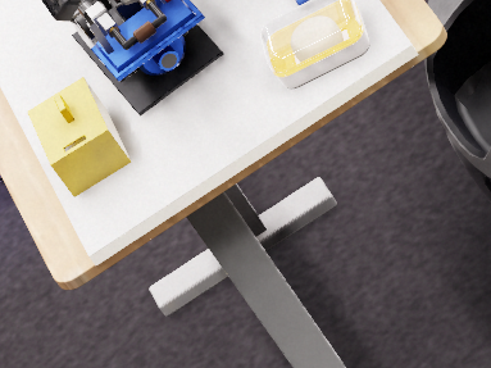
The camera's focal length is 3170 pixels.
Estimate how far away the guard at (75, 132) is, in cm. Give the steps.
Physical size ~ 13.2 cm
Endpoints: (52, 95), (104, 179)
Size in pixels = sqrt((104 - 52)**2 + (179 - 95)**2) = 99 px
Depth = focal length * physical size / size in pixels = 3170 * 13.2 / 99 = 422.7 cm
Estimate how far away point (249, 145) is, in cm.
408.2
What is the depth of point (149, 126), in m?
4.200
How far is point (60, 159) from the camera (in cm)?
412.3
